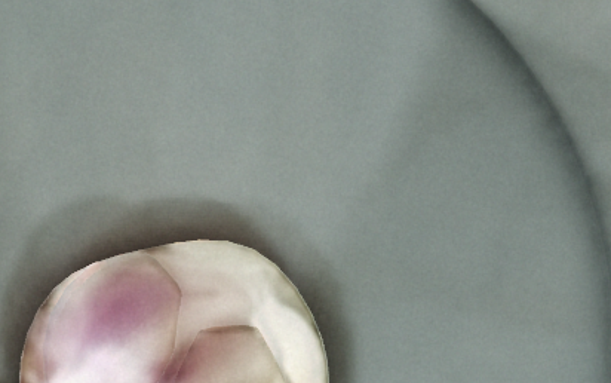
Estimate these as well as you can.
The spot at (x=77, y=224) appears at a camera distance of 7.7 inches.
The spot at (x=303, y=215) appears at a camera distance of 8.0 inches.
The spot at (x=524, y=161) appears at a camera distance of 8.3 inches.
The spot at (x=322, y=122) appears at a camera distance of 7.9 inches.
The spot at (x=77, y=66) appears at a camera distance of 7.5 inches.
